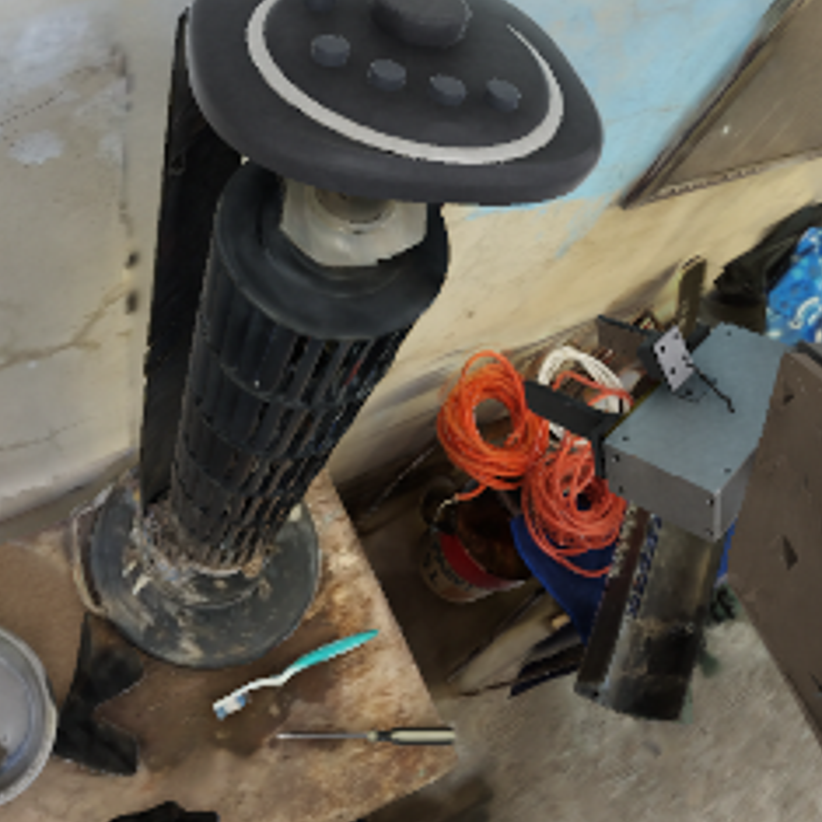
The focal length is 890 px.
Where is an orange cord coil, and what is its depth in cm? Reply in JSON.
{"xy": [449, 435], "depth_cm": 117.4}
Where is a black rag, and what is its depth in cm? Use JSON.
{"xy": [117, 659], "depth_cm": 85.3}
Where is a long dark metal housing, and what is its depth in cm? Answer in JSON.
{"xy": [683, 578], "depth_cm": 114.8}
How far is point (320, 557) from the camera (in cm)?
91.6
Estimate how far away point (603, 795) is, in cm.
166.5
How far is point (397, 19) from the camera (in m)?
0.230
